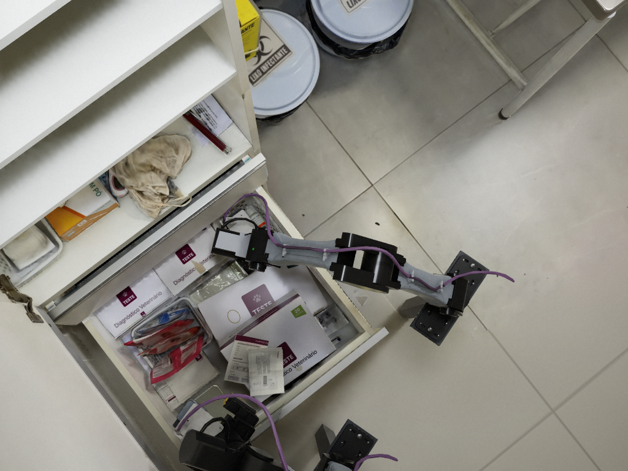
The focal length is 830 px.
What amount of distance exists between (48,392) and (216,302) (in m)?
0.709

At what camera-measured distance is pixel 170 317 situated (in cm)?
186.6

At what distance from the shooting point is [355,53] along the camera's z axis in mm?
2361

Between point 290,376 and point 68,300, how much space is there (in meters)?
0.524

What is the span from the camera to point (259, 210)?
1.984 m

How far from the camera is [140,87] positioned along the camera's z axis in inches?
45.50

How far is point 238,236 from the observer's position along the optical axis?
1.711 meters

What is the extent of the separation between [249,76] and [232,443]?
1192mm

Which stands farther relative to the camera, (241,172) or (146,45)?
(241,172)

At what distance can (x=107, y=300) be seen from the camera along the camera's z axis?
175.2 centimetres

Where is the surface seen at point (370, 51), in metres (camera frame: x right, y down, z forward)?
(0.161, -0.527, 2.367)

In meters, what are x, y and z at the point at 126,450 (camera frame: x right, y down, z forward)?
(-0.314, 0.361, 1.385)

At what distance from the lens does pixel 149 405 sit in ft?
5.823

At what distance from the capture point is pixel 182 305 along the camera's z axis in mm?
1975

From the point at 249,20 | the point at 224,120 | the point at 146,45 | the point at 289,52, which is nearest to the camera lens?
the point at 146,45

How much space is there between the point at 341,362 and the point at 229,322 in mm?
297

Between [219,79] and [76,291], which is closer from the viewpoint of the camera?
[219,79]

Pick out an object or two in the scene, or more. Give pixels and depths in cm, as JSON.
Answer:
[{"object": "beige cloth", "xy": [153, 158], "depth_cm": 153.7}, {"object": "white test kit box", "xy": [297, 340], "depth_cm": 182.4}, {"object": "white printed paper", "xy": [264, 364], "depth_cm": 181.3}]
